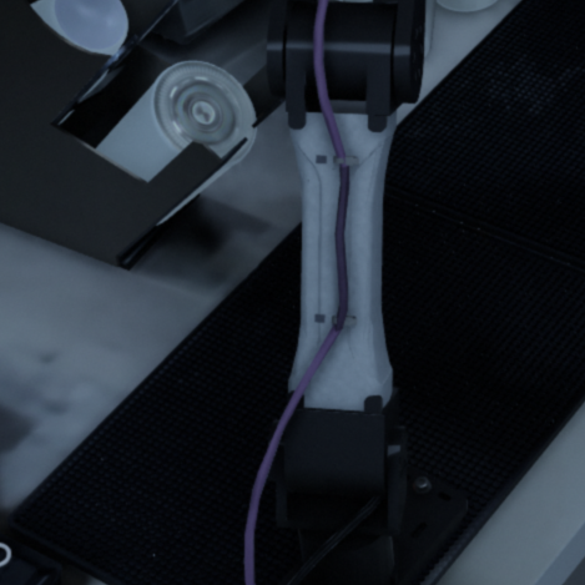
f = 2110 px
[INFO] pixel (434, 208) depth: 1.76 meters.
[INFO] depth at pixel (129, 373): 1.66 meters.
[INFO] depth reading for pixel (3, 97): 1.67 meters.
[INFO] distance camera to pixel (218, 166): 1.58 meters.
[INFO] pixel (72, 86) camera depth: 1.61 meters.
